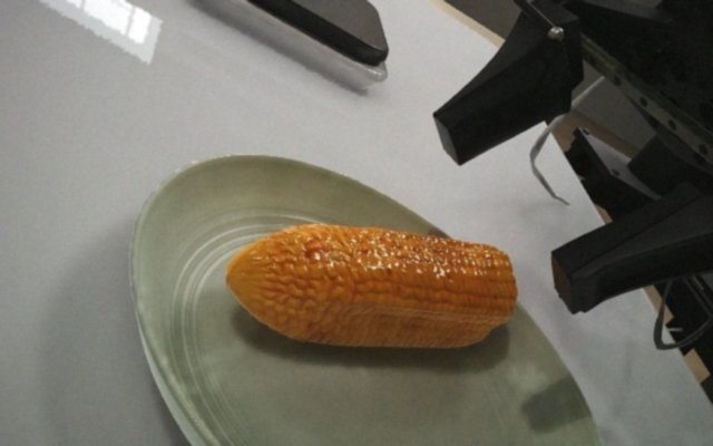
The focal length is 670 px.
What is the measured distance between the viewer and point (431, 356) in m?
0.279

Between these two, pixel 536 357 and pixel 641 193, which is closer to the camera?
pixel 536 357

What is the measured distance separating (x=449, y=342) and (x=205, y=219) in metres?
0.110

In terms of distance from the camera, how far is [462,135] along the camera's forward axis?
10.73 inches

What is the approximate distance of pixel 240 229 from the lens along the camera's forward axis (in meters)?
0.272

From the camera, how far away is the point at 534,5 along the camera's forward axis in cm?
28.5

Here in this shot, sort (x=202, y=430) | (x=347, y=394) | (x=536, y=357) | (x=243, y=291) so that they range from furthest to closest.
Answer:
(x=536, y=357)
(x=347, y=394)
(x=243, y=291)
(x=202, y=430)

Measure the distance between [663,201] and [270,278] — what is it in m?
0.131

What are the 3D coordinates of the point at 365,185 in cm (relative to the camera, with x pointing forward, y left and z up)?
(31.5, -0.4, 1.7)

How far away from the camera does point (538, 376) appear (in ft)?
0.941

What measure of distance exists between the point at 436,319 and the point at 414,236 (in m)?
0.033

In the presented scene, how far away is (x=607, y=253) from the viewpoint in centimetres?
21.9

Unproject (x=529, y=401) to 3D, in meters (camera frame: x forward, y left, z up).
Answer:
(0.279, -0.072, -0.074)

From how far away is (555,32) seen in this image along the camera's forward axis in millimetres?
268

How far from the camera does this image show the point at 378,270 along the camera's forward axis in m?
0.232

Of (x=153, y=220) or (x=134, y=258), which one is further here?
(x=153, y=220)

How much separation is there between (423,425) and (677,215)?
0.112 m
